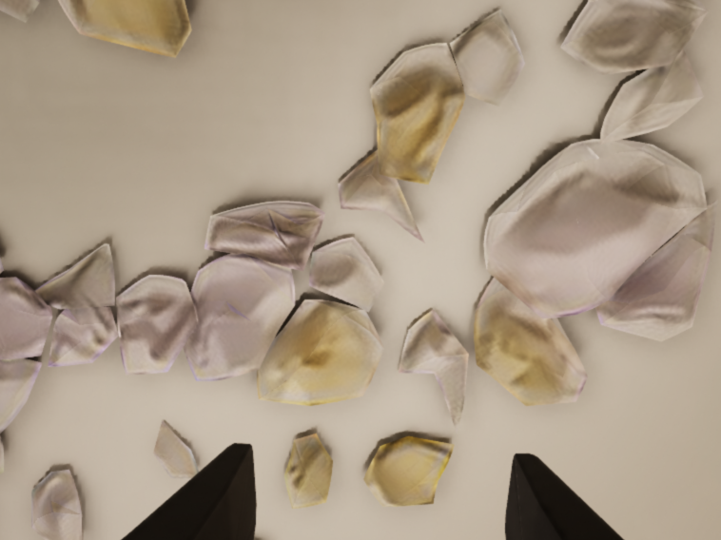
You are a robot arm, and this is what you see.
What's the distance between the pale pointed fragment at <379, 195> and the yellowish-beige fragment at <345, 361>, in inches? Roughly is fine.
2 inches

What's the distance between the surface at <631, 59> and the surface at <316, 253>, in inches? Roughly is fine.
4 inches

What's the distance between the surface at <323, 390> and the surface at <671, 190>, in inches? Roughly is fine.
4 inches

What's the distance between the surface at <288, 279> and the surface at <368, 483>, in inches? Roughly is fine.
3 inches

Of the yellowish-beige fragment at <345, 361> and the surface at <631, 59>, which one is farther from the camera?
the yellowish-beige fragment at <345, 361>

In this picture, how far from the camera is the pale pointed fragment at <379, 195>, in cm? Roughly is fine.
20 centimeters

